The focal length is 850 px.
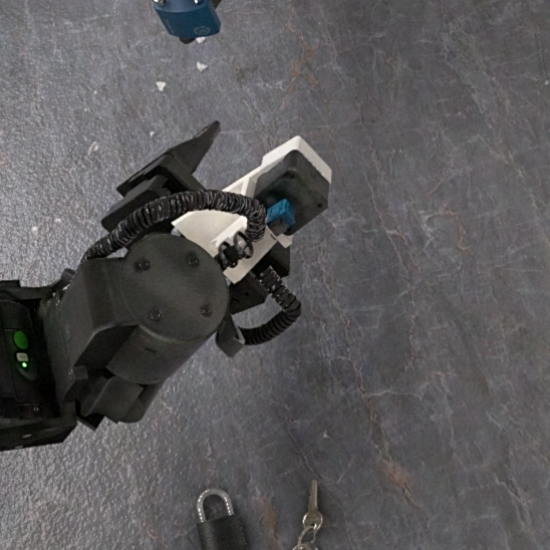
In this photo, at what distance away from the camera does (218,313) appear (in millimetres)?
409

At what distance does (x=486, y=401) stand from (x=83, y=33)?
18.95 inches

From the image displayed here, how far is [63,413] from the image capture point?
435 mm

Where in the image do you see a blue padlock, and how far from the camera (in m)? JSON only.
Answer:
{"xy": [193, 10], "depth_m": 0.548}

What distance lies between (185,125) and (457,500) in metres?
0.38

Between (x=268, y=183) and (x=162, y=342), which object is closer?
(x=162, y=342)

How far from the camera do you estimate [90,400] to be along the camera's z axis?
0.46 m

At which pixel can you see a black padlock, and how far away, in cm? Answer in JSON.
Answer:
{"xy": [228, 537], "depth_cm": 61.9}

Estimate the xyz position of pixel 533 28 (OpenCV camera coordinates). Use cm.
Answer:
(22.6, -21.9, 80.0)

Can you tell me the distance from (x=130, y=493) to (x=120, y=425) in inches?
2.09

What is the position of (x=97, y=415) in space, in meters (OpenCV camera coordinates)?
(-0.103, 0.081, 0.485)

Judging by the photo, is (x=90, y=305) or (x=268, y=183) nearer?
(x=90, y=305)

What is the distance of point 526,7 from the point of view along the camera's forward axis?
0.81 m

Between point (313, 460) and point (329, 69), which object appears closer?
point (313, 460)

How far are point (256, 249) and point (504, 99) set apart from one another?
1.206 ft

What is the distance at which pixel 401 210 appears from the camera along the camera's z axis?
732 millimetres

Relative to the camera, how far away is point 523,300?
0.71 meters

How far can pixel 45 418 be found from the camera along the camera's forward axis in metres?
0.43

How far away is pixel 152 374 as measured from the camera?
42.6 centimetres
